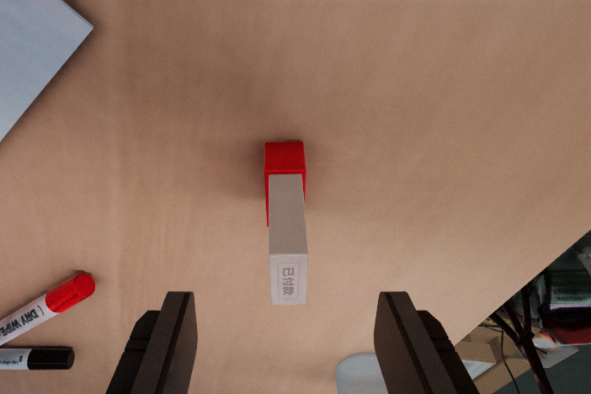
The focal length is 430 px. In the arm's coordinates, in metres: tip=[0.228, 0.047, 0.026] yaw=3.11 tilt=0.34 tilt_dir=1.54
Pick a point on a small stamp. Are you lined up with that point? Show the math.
Small stamp: at (285, 167)
Spot straight below the gripper: (279, 122)
Offset right in the picture ≈ 0.002 m
Offset up in the picture ≈ -0.010 m
Picture right, in the arm's axes = (cos(yaw), sin(yaw)) = (cos(3.11), sin(3.11)) = (-1.000, 0.032)
Picture up, in the arm's axes = (-sin(yaw), cos(yaw)) = (-0.032, -1.000)
Move = offset right × picture right + offset up × picture up = 0.002 × (-1.000, 0.032) + (-0.010) × (-0.032, -1.000) = (-0.002, 0.010) m
New position = tip + move = (0.228, 0.047) + (-0.002, 0.010) = (0.226, 0.057) m
Distance to move = √((-0.002)² + 0.010²) = 0.010 m
Lined up (within 0.02 m)? 0.010 < 0.02, so yes
